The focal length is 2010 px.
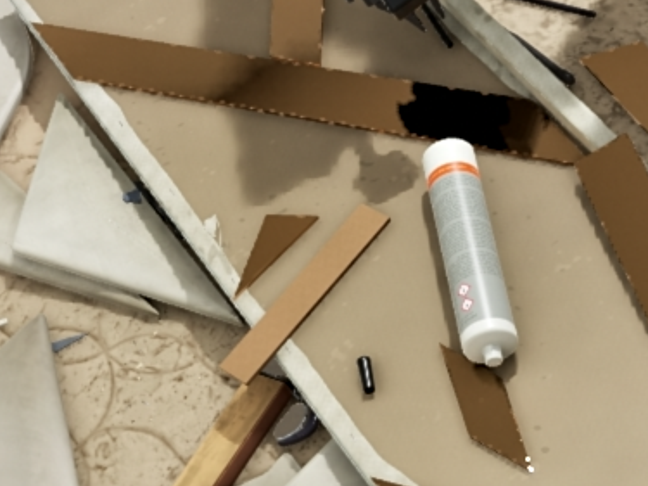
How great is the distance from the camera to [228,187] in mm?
1931

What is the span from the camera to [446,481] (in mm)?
1651

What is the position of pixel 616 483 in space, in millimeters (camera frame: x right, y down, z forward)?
(233, 192, 1596)

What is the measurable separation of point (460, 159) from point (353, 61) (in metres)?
0.228

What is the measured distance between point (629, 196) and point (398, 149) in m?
0.253

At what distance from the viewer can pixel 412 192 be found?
6.065 feet

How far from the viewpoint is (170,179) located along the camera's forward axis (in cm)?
196.3

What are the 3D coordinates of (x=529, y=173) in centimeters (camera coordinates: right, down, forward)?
(18.6, -6.3, 181.4)

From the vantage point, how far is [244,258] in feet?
6.138

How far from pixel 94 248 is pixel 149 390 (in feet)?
0.553

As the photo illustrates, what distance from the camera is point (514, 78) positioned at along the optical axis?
1.886m

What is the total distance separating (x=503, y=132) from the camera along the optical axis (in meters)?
1.846

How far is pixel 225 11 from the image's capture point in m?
2.079

